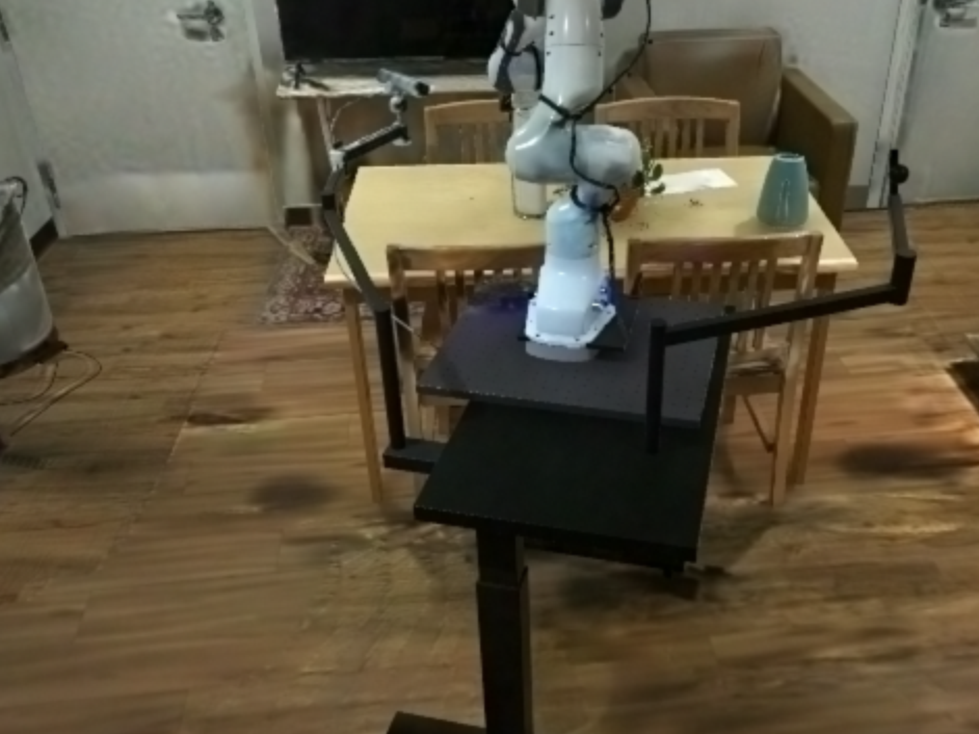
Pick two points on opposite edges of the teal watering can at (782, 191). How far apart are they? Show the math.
Real size ≈ 19.0 cm
Edges: (782, 153), (782, 228)
Size in the image = 228 − 153 = 75 px
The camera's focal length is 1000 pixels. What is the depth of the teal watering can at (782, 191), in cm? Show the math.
Distance = focal length × real size / size in the image = 1000 × 19.0 / 75 = 253.3 cm
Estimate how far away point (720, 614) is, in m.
2.487
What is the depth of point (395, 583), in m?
2.583
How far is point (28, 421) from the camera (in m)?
3.203
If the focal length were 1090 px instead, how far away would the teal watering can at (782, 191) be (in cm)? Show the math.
Distance = focal length × real size / size in the image = 1090 × 19.0 / 75 = 276.1 cm
